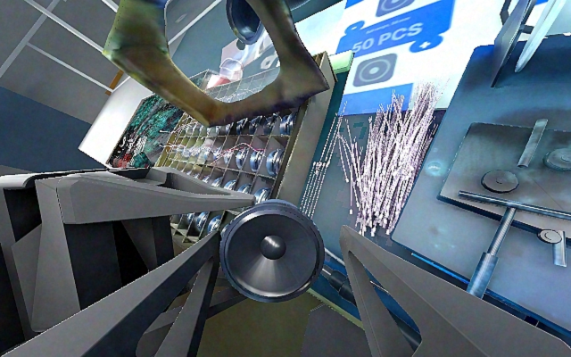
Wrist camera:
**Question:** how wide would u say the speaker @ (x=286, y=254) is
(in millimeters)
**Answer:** About 59mm across.

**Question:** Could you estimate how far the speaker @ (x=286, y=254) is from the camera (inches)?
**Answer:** Around 4.1in.

